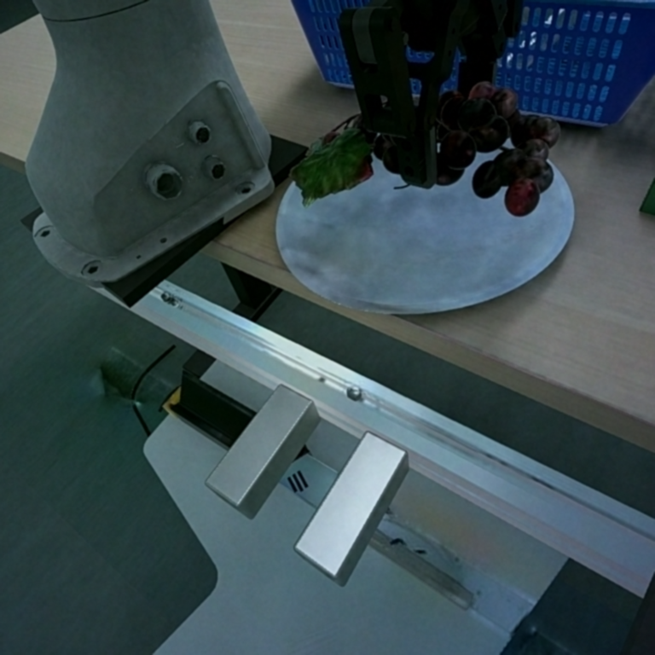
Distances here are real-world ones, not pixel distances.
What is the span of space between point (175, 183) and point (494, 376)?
10.14 inches

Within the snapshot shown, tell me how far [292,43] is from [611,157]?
0.406 m

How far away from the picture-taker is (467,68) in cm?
28.2

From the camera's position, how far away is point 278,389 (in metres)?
0.313

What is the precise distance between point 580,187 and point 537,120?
9.6 centimetres

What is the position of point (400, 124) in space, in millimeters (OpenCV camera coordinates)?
(36, -99, 223)

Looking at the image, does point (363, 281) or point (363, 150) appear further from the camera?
point (363, 281)

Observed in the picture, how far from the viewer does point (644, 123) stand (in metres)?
0.362

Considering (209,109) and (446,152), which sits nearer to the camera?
(446,152)

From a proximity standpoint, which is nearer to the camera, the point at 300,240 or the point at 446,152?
the point at 446,152

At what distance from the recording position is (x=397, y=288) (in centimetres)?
29.8

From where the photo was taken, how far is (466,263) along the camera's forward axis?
305 millimetres

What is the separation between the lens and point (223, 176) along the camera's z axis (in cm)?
36.8

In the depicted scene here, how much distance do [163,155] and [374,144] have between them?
0.151 metres

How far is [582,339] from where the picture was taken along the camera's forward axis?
0.848 ft

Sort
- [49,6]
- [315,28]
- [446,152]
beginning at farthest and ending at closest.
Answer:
[315,28], [49,6], [446,152]

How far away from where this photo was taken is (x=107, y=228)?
0.330m

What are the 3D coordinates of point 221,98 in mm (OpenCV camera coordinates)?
(-77, -166, 330)

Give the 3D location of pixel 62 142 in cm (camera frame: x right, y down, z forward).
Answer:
(-18.2, -12.7, 31.3)

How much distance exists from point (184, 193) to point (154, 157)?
0.120ft

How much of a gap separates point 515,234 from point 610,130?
146 millimetres

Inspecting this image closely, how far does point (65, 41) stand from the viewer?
11.68 inches

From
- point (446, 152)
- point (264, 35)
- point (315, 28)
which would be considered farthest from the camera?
point (264, 35)
